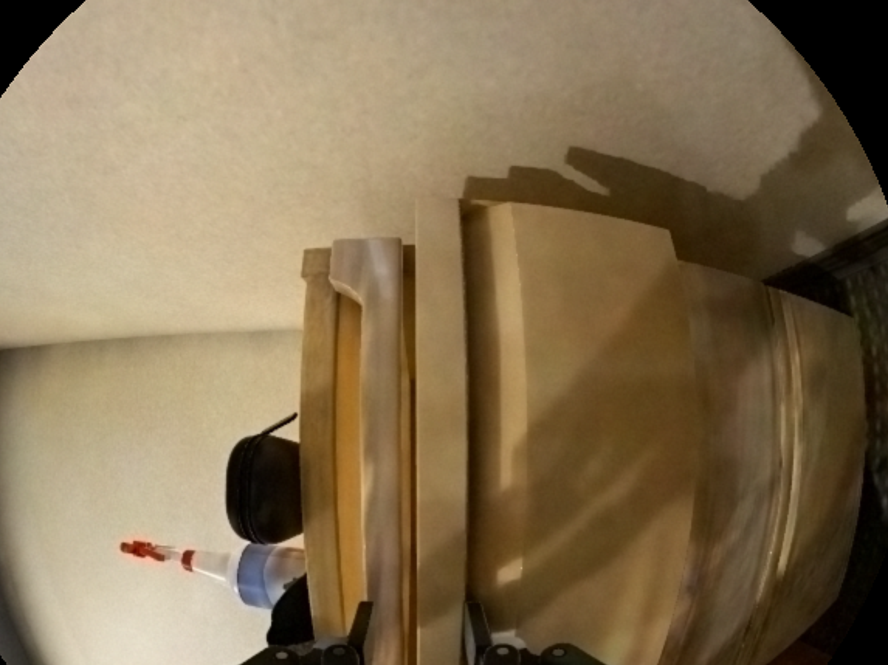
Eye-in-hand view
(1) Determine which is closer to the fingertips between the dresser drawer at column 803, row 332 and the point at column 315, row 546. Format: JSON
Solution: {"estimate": "point at column 315, row 546"}
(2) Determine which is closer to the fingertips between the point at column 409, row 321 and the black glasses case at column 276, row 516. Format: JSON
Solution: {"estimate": "black glasses case"}
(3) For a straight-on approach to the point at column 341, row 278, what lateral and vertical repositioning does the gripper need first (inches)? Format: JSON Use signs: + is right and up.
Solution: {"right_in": -1.5, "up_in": 6.4}
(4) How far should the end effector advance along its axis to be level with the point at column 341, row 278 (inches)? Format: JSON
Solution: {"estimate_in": 0.5}
